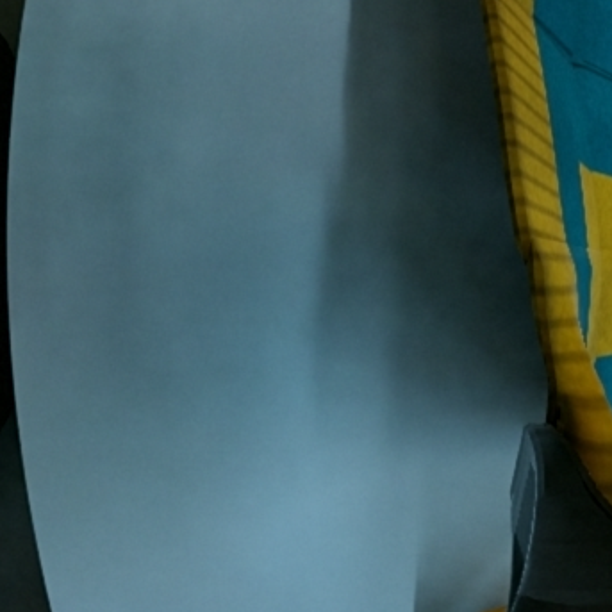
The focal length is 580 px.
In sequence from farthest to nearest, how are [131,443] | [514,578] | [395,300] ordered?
[395,300]
[131,443]
[514,578]

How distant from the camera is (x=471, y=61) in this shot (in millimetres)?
185

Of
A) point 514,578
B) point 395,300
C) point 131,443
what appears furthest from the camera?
point 395,300

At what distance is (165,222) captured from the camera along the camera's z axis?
15.9 cm

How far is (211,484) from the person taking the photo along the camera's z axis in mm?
170

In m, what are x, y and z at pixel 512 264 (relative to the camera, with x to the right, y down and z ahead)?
(0.073, -0.016, 0.198)

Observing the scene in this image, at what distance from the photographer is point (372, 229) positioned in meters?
0.18

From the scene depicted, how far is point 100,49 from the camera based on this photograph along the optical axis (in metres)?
0.15

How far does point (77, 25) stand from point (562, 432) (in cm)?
16.2

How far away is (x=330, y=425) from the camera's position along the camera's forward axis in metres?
0.18

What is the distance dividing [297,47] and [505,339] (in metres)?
0.12

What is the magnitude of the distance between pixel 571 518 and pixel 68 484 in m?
0.14

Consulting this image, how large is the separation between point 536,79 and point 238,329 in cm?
11.1

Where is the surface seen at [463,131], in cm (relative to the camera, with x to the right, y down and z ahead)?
(5.2, -6.0, 18.7)

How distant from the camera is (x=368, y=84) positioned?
0.17m

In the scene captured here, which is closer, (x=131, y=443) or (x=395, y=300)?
(x=131, y=443)

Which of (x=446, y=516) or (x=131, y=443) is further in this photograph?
(x=446, y=516)

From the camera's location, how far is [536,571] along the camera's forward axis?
0.06 metres

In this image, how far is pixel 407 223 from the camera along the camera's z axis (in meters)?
0.18

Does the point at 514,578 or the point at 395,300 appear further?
the point at 395,300

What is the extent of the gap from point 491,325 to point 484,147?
2.48 inches

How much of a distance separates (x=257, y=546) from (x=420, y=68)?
16.5 centimetres

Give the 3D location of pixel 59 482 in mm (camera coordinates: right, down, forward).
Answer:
(-73, 49, 154)
